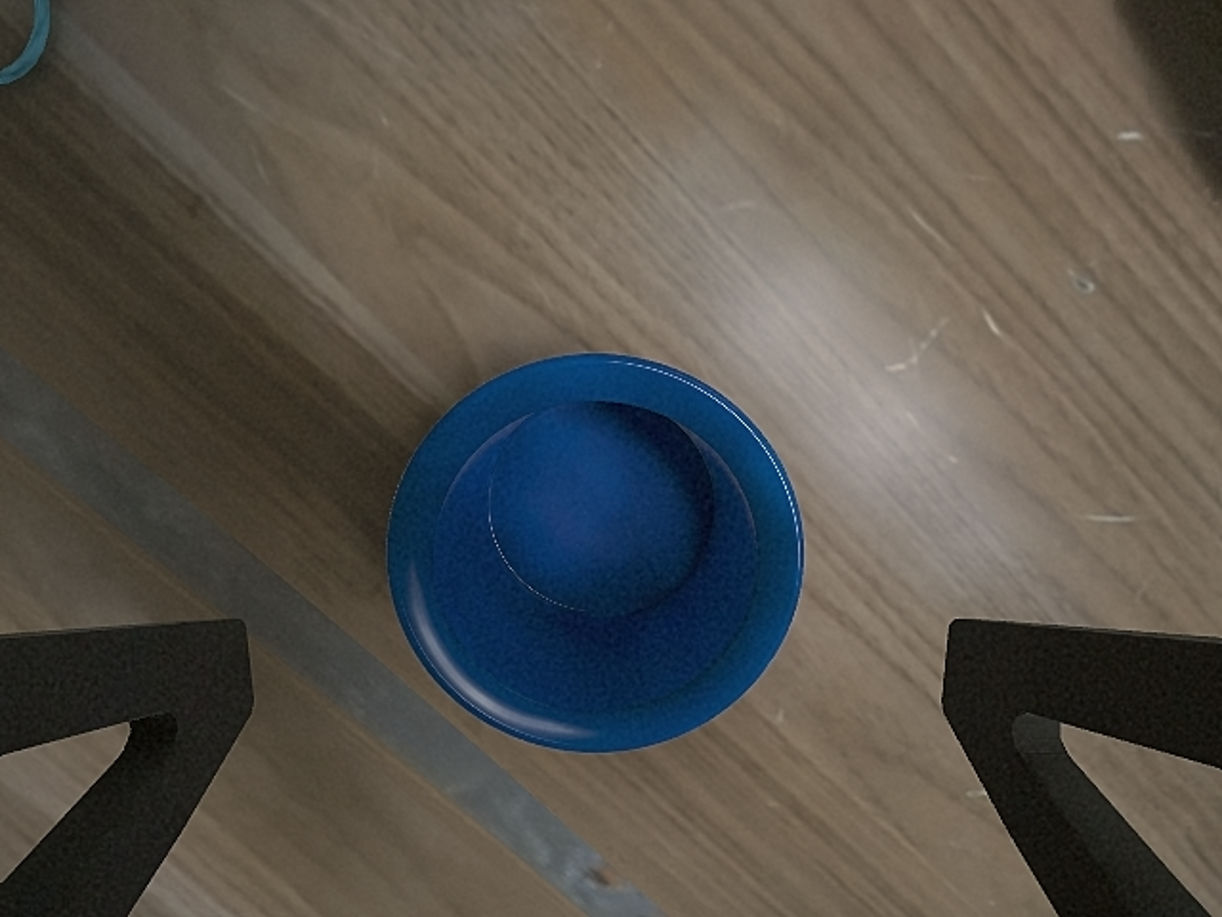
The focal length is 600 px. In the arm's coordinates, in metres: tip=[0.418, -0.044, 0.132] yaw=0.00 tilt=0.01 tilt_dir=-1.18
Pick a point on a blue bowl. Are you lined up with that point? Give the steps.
Blue bowl: at (518, 593)
Where the gripper would land: (602, 518)
Gap right in the picture ≈ -0.022 m
Gap up in the picture ≈ -0.020 m
Picture right, in the arm's axes = (cos(yaw), sin(yaw)) = (cos(0.00), sin(0.00)) = (1.000, 0.000)
Picture up, in the arm's axes = (-sin(yaw), cos(yaw)) = (0.000, 1.000)
Move = gap right * picture right + gap up * picture up = -0.022 * (1.000, 0.000) + (-0.020) * (0.000, 1.000) = (-0.022, -0.020) m
Target = tip + move = (0.418, -0.044) + (-0.022, -0.020) = (0.396, -0.064) m
Distance to move = sqrt((-0.022)^2 + (-0.020)^2) = 0.030 m
Lined up (within 0.02 m)? 0.030 >= 0.02, so no
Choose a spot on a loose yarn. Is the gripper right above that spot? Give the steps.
Loose yarn: at (4, 79)
Where the gripper would land: (602, 518)
Gap right in the picture ≈ -0.140 m
Gap up in the picture ≈ 0.106 m
Picture right, in the arm's axes = (cos(yaw), sin(yaw)) = (cos(0.00), sin(0.00)) = (1.000, 0.000)
Picture up, in the arm's axes = (-sin(yaw), cos(yaw)) = (0.000, 1.000)
Move = gap right * picture right + gap up * picture up = -0.140 * (1.000, 0.000) + 0.106 * (0.000, 1.000) = (-0.140, 0.106) m
Target = tip + move = (0.418, -0.044) + (-0.140, 0.106) = (0.278, 0.062) m
Distance to move = sqrt((-0.140)^2 + 0.106^2) = 0.176 m
Lined up (within 0.02 m)? 0.176 >= 0.02, so no
